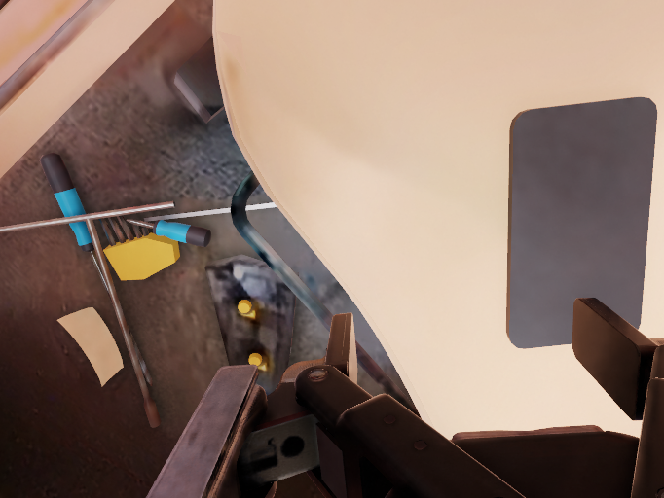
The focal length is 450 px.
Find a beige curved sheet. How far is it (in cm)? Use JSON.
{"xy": [99, 339], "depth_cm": 53.6}
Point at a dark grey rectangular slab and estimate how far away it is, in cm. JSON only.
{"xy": [603, 169], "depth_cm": 21.1}
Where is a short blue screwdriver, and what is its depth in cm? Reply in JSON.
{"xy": [184, 232], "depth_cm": 47.8}
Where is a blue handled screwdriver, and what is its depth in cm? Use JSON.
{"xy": [62, 179], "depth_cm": 46.8}
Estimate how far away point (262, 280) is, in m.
0.495
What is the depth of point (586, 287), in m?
0.225
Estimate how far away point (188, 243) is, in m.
0.484
